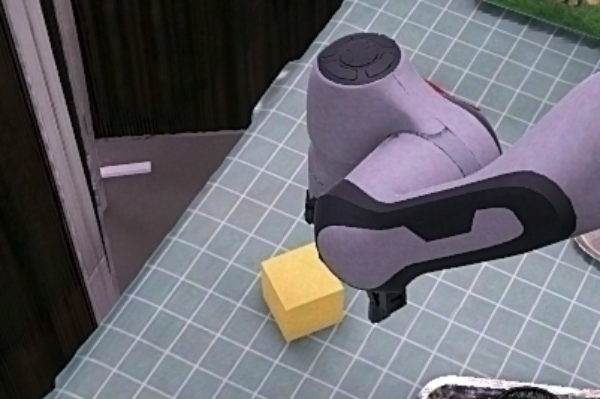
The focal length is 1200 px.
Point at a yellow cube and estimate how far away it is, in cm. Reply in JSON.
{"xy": [292, 302], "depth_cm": 133.4}
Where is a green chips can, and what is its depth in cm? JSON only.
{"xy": [578, 5], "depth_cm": 164.0}
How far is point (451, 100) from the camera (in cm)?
100.2
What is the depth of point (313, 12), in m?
2.03
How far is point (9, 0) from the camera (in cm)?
125.3
